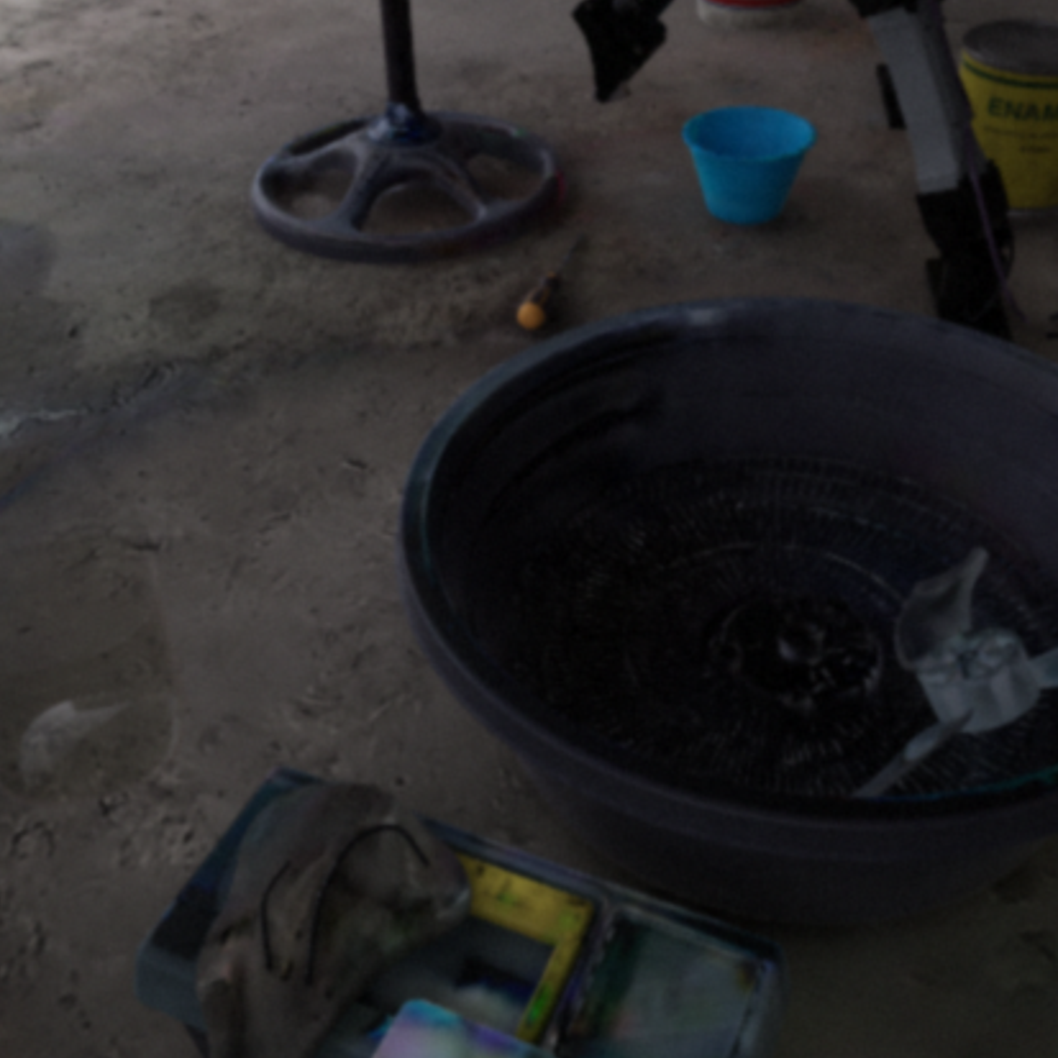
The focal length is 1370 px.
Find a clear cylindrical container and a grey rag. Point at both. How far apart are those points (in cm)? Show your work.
Clear cylindrical container: pixel (73, 733), depth ≈ 94.7 cm
Grey rag: pixel (362, 877), depth ≈ 77.5 cm
Gap across the image ≈ 22.4 cm
Depth gap = 94.7 − 77.5 = 17.2 cm
Distance = √(gap across the image² + depth gap²) = √(22.4² + 17.2²) = 28.2 cm
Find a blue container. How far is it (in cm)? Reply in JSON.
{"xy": [744, 149], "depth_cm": 177.5}
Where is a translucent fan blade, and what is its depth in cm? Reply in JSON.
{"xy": [969, 680], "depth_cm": 89.8}
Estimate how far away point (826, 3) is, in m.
2.415
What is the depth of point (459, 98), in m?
2.105
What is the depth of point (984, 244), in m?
1.458
